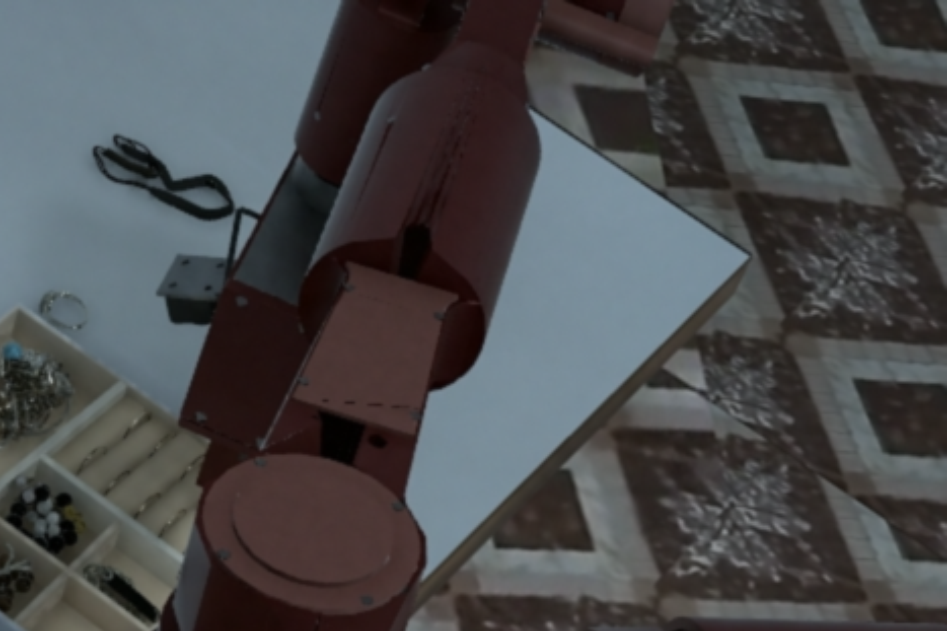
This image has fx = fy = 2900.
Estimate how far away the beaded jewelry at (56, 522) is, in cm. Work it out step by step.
True size ≈ 3.2 cm
Edges: (20, 495), (78, 538)
Size in the image = √((78 - 20)² + (538 - 495)²) = 72 px
Depth = focal length × true size / size in the image = 2900 × 3.2 / 72 = 128.9 cm
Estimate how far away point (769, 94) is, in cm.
293.5
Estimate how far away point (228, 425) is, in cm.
117.2
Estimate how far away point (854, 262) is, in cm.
278.7
